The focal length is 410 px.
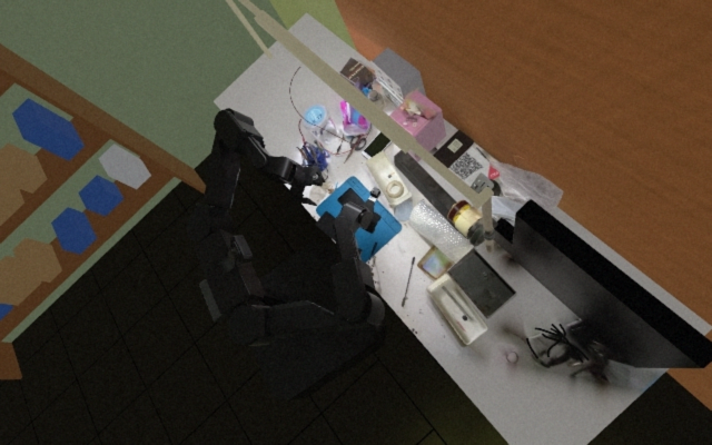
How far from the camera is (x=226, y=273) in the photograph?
4.239 ft

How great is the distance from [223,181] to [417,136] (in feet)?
2.230

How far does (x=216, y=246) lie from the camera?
1.340 m

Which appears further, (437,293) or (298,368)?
(298,368)

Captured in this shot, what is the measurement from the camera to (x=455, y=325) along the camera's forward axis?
1309 mm

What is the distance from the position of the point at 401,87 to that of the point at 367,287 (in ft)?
2.275

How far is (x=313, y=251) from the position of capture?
6.963 ft

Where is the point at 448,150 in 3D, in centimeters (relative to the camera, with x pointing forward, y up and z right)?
(149.8, 26.0, 33.7)

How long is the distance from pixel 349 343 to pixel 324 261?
1.376ft

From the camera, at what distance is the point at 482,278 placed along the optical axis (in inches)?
50.15

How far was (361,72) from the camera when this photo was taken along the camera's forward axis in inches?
66.81

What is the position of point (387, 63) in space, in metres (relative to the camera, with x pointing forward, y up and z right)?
(1.441, 0.553, 0.111)

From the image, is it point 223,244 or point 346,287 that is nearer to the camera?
point 346,287

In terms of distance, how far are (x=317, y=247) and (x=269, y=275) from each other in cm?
29.5

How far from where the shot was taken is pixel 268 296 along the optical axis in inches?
67.65

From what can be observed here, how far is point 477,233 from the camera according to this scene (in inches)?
46.73
